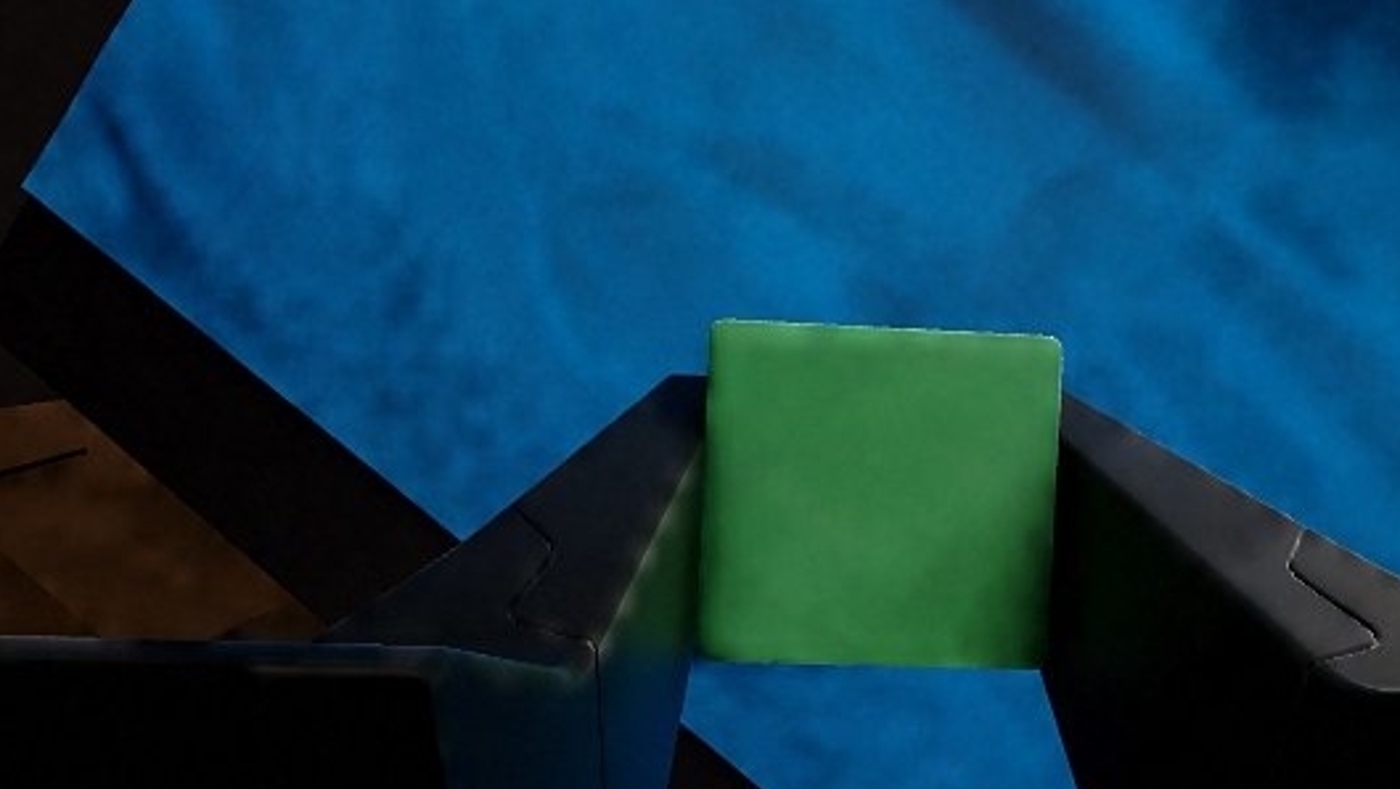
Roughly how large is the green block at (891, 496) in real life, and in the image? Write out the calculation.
True span ≈ 2.9 cm
Edges: (704, 489), (1055, 503)
Span in the image = √((1055 − 704)² + (503 − 489)²) = 351 px
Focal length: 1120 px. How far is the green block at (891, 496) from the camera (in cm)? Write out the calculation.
Depth = focal length × true span / span in the image = 1120 × 2.9 / 351 = 9.3 cm
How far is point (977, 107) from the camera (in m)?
0.25
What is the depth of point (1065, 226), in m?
0.25
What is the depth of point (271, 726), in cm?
3.8
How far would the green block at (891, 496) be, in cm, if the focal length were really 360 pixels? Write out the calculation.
Depth = focal length × true span / span in the image = 360 × 2.9 / 351 = 3.0 cm
